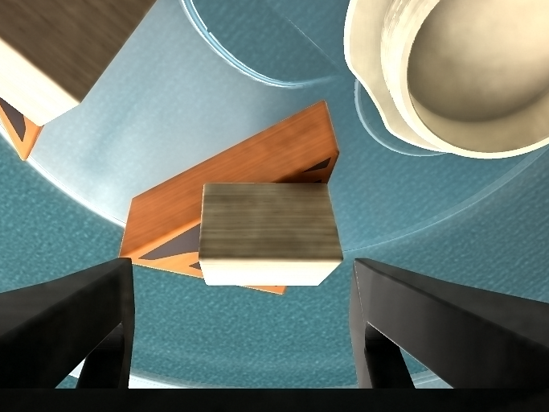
Prompt: how far past the spot at (368, 299) is the spot at (219, 271), depth-wise
Response: 3 centimetres

Prompt: What's the as-the-crow-flies distance from the spot at (349, 64) to the spot at (26, 69)?
Response: 8 centimetres

Prompt: Tell me if the spot at (26, 69) is nearer to the camera than 7.4 centimetres. Reply YES or NO.
Response: NO

Prompt: distance from camera to the spot at (409, 131)?
Response: 18 centimetres

Prompt: What is the Euclidean distance between the spot at (409, 131) and the spot at (219, 271)?
Response: 6 centimetres

